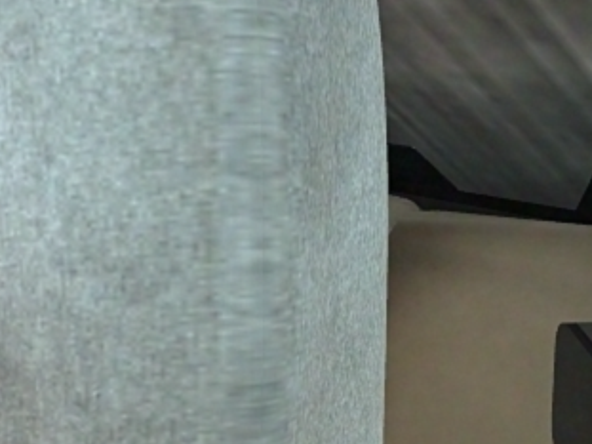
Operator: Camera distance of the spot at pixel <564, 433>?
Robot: 14.4 cm
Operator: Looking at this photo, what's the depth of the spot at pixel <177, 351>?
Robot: 16.4 cm
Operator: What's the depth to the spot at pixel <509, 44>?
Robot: 40.5 cm
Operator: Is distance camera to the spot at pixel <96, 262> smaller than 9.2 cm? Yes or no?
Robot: no
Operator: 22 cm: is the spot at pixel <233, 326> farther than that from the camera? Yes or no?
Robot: no
